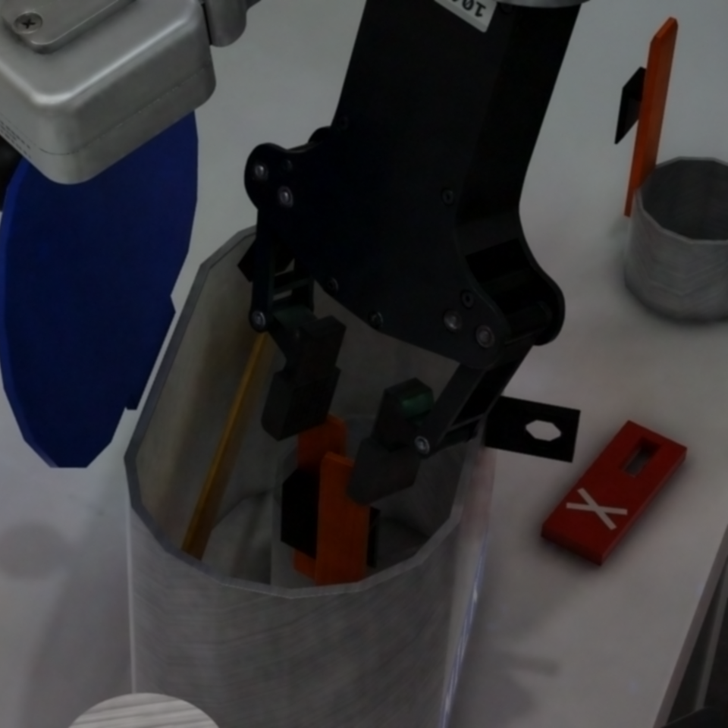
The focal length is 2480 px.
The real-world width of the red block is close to 2.3 centimetres.
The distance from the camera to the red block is 78.1 centimetres.
